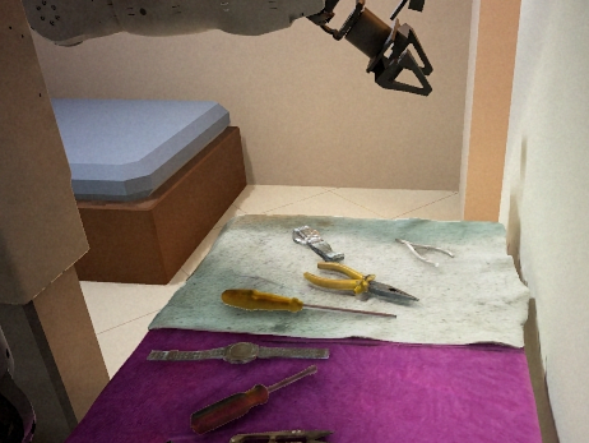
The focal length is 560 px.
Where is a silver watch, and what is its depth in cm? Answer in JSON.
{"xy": [231, 351], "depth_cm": 62.0}
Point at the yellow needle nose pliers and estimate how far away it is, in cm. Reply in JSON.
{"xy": [375, 287], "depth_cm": 71.6}
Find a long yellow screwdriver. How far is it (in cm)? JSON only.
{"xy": [232, 299], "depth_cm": 68.5}
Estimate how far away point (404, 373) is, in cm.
59.8
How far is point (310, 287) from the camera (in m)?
0.744
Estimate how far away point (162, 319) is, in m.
0.682
